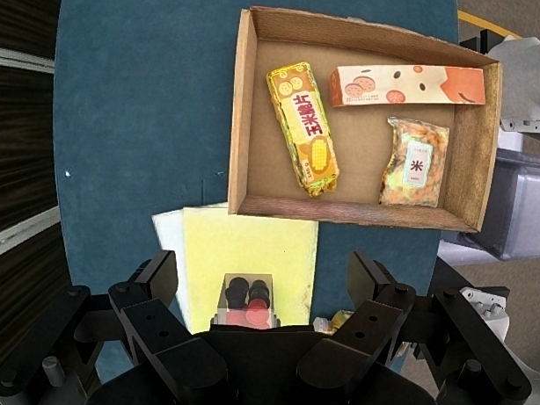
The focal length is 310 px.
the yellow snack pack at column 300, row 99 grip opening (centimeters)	6.1
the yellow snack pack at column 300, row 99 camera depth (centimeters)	38.9
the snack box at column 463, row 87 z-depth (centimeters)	34.3
